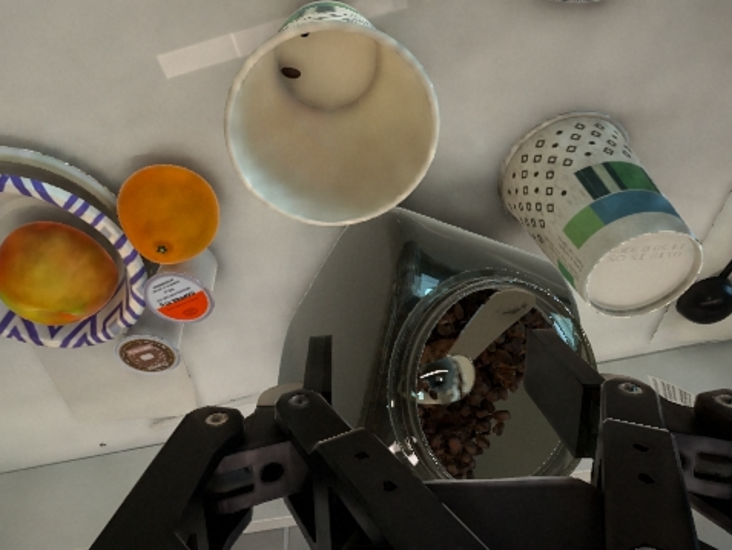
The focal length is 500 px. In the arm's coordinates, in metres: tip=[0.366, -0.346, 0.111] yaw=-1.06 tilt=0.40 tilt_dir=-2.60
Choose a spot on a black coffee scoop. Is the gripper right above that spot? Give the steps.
Black coffee scoop: pixel (702, 309)
Spot straight below the gripper: (374, 121)
Gap right in the image ~ 0.271 m
Gap up in the image ~ -0.165 m
Image right, in the arm's axes = (cos(yaw), sin(yaw)) = (cos(-1.06), sin(-1.06)) = (0.489, -0.872)
Image up, in the arm's axes = (-sin(yaw), cos(yaw)) = (0.872, 0.489)
Move = gap right * image right + gap up * image up = 0.271 * (0.489, -0.872) + (-0.165) * (0.872, 0.489) = (-0.011, -0.317) m
Goal = tip + move = (0.366, -0.346) + (-0.011, -0.317) = (0.355, -0.663) m
Length of the move = sqrt((-0.011)**2 + (-0.317)**2) = 0.317 m
Lined up (within 0.02 m)? 0.317 >= 0.02, so no
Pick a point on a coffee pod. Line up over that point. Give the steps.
Coffee pod: pixel (166, 295)
Spot straight below the gripper: (374, 121)
Gap right in the image ~ -0.149 m
Gap up in the image ~ -0.102 m
Image right, in the arm's axes = (cos(yaw), sin(yaw)) = (cos(-1.06), sin(-1.06)) = (0.489, -0.872)
Image up, in the arm's axes = (-sin(yaw), cos(yaw)) = (0.872, 0.489)
Move = gap right * image right + gap up * image up = -0.149 * (0.489, -0.872) + (-0.102) * (0.872, 0.489) = (-0.162, 0.080) m
Goal = tip + move = (0.366, -0.346) + (-0.162, 0.080) = (0.204, -0.266) m
Length of the move = sqrt((-0.162)**2 + 0.080**2) = 0.181 m
Lined up before moving (within 0.02 m)? 0.181 >= 0.02, so no
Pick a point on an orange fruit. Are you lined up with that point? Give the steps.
Orange fruit: pixel (149, 218)
Spot straight below the gripper: (374, 121)
Gap right in the image ~ -0.139 m
Gap up in the image ~ -0.032 m
Image right, in the arm's axes = (cos(yaw), sin(yaw)) = (cos(-1.06), sin(-1.06)) = (0.489, -0.872)
Image up, in the arm's axes = (-sin(yaw), cos(yaw)) = (0.872, 0.489)
Move = gap right * image right + gap up * image up = -0.139 * (0.489, -0.872) + (-0.032) * (0.872, 0.489) = (-0.096, 0.106) m
Goal = tip + move = (0.366, -0.346) + (-0.096, 0.106) = (0.270, -0.240) m
Length of the move = sqrt((-0.096)**2 + 0.106**2) = 0.143 m
Lined up (within 0.02 m)? 0.143 >= 0.02, so no
